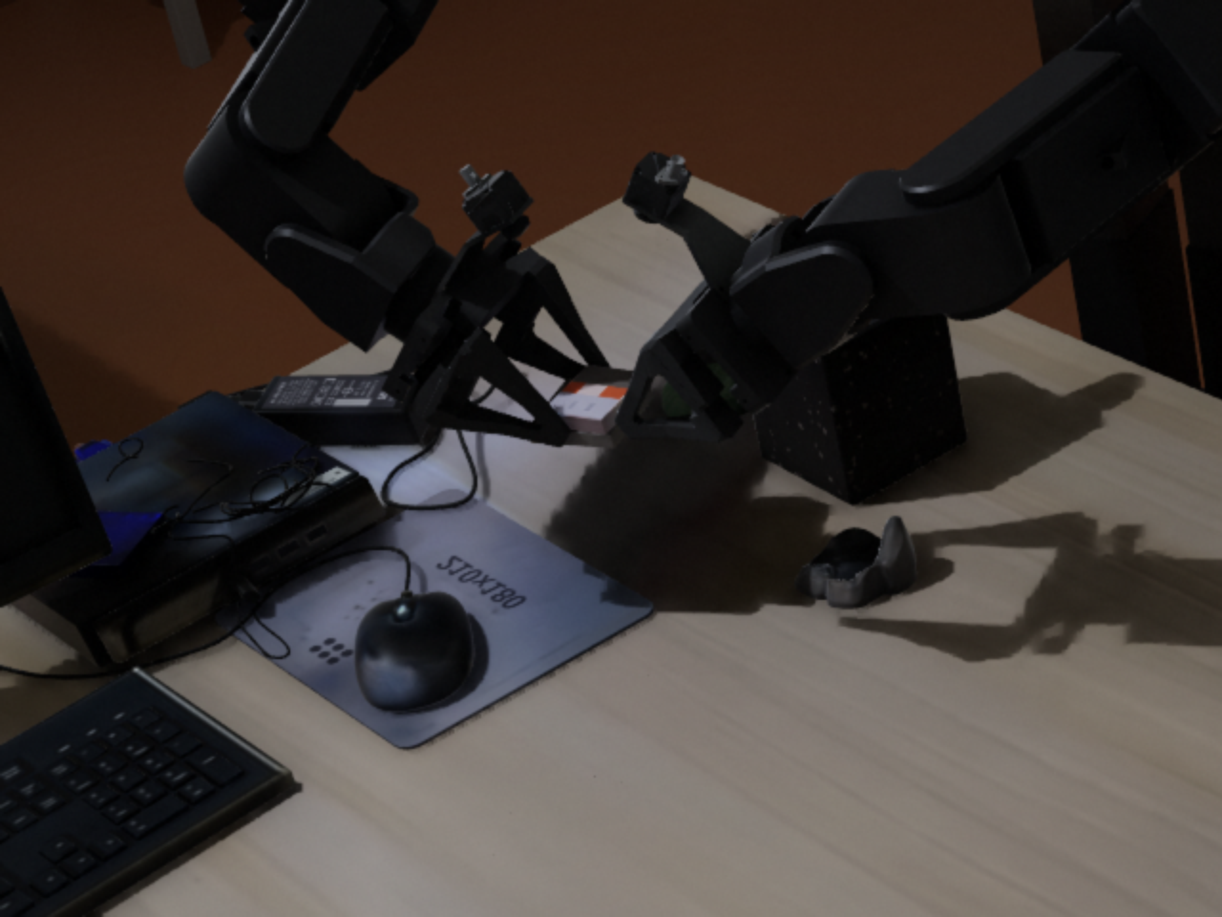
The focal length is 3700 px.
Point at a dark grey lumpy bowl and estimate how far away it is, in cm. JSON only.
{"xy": [856, 566], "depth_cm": 210.1}
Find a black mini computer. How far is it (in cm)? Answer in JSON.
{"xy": [119, 621], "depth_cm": 214.5}
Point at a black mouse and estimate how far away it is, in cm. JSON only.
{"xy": [421, 639], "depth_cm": 206.6}
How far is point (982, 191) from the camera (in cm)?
185.9
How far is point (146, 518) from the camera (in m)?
2.208
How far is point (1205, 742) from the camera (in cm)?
190.8
